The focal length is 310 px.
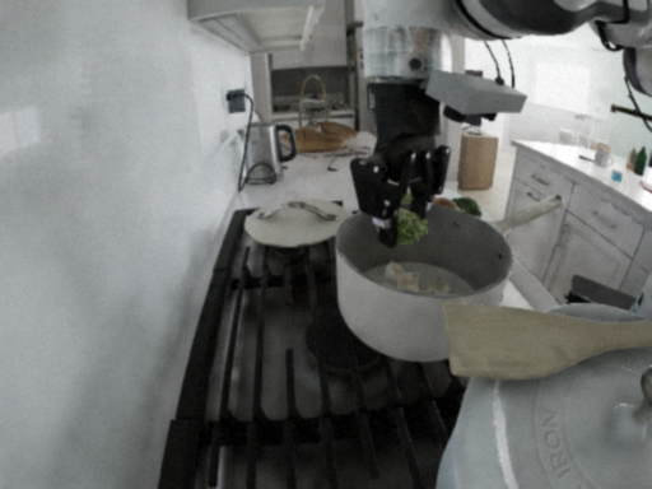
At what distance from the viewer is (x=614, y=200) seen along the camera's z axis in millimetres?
989

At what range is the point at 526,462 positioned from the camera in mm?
108

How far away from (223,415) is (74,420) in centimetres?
14.5

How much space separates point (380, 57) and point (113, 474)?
1.500 ft

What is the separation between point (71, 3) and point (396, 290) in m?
0.409

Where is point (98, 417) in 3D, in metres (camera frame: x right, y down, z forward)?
(-0.206, 0.156, 0.197)

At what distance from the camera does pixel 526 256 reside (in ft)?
5.651

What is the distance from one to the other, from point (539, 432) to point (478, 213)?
0.482 m

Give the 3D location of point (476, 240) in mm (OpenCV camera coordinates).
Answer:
(198, -6, 374)

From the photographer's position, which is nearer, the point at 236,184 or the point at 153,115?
the point at 153,115

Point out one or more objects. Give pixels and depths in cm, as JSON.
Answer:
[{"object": "silver electric kettle", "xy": [264, 145], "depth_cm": 92.1}, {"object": "wooden utensil", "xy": [515, 343], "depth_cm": 16.1}, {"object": "hob grate", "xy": [410, 422], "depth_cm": 28.0}, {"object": "broccoli floret", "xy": [414, 231], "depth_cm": 31.9}]

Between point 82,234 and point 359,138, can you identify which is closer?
point 82,234

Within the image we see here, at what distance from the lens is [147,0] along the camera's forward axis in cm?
29.5

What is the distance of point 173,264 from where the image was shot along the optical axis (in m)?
0.438

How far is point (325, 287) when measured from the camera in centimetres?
54.1

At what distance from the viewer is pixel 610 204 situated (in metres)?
1.010

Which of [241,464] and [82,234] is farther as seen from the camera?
[241,464]

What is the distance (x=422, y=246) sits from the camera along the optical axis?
0.439 meters
